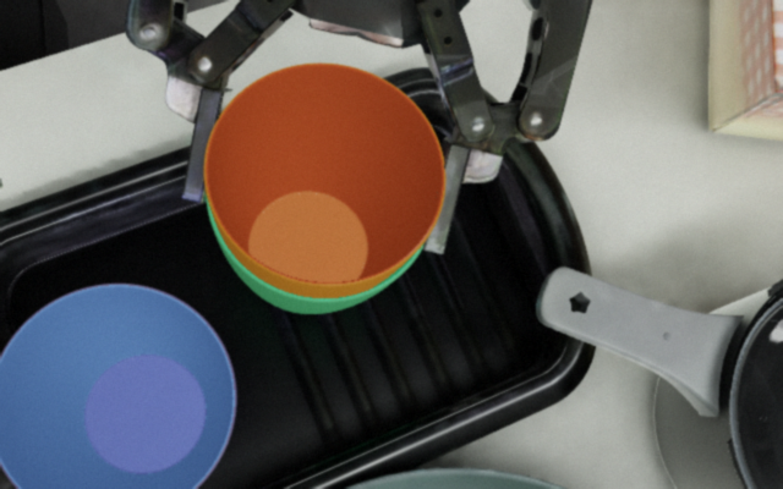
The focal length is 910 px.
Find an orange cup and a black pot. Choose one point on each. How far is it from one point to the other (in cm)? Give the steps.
Orange cup: pixel (327, 220), depth ≈ 37.0 cm
Black pot: pixel (649, 334), depth ≈ 33.1 cm
Difference in the image plane ≈ 12.7 cm
Depth difference = 37.0 − 33.1 = 3.9 cm
Distance = √(difference in the image plane² + depth difference²) = √(12.7² + 3.9²) = 13.3 cm
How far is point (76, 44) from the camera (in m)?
1.198
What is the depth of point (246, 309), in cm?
38.5
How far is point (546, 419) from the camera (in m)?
0.395
